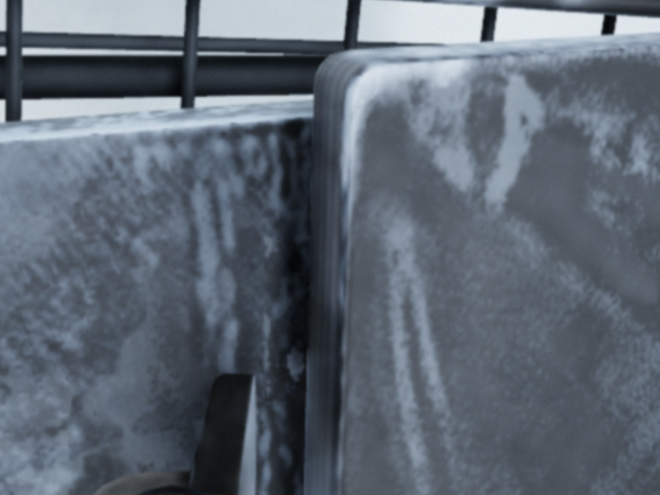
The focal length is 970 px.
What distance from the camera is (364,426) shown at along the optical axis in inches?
5.78

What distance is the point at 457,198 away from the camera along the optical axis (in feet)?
0.465

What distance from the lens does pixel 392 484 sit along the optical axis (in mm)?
154

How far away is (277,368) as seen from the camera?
0.160m

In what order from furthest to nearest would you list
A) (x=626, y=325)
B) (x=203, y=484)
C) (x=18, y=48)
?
(x=626, y=325), (x=18, y=48), (x=203, y=484)

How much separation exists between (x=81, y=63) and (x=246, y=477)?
7.2cm

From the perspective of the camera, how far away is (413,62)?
13.0cm

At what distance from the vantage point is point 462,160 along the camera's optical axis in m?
0.140

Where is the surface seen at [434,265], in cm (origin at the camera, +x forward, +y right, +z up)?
(14.4, 1.5, -0.3)

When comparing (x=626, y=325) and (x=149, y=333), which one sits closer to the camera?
(x=149, y=333)

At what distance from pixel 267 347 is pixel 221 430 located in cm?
2.7

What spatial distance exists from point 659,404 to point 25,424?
0.114 m

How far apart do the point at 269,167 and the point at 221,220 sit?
0.011m

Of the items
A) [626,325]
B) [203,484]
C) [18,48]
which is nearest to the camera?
[203,484]

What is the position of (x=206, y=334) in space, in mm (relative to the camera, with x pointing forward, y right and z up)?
(152, -19, -14)

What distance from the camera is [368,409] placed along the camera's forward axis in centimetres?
14.6

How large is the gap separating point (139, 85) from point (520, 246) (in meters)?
0.068

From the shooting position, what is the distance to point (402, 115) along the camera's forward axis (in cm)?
13.2

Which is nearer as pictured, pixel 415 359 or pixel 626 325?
pixel 415 359

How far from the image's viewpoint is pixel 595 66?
147 millimetres

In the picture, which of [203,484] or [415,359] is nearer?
[203,484]

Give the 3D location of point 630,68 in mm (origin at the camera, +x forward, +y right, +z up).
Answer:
(151, 47, 28)
